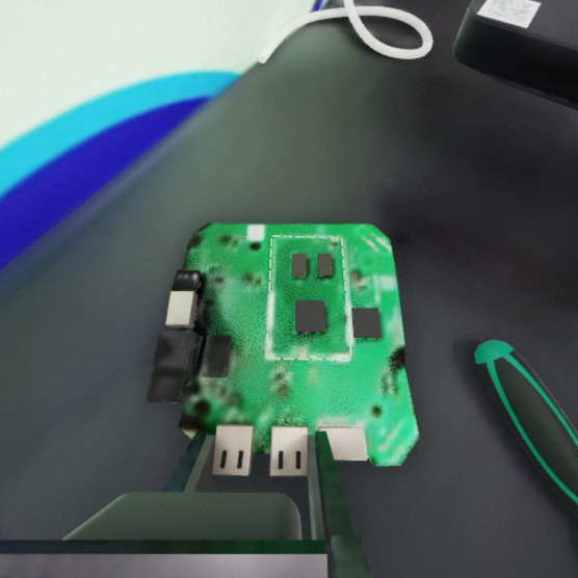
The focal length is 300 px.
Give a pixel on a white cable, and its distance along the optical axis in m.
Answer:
(278, 37), 0.206 m

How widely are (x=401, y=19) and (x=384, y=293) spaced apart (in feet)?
0.772

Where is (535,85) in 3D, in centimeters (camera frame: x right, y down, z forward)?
(10.9, -9.0, 12.2)

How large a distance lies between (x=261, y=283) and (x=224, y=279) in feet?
0.059

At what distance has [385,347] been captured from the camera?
0.441 feet

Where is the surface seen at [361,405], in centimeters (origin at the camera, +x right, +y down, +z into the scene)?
(2.8, 4.4, 12.8)

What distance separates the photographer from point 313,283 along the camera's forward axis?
0.143m

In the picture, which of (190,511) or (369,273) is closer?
(190,511)

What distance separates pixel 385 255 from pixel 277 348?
0.222 ft

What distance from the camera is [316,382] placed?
131 mm

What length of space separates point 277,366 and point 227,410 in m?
0.025

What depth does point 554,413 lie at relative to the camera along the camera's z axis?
12.1 centimetres

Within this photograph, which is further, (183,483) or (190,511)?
(183,483)

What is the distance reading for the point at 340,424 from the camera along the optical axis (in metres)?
0.126

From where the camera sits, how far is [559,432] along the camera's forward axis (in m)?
0.119

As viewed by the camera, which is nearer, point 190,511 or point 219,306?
point 190,511

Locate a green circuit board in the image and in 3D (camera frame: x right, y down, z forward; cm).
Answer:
[288, 314], at (0.0, 1.0, 13.9)

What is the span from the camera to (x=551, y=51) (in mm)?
110

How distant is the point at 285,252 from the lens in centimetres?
14.8
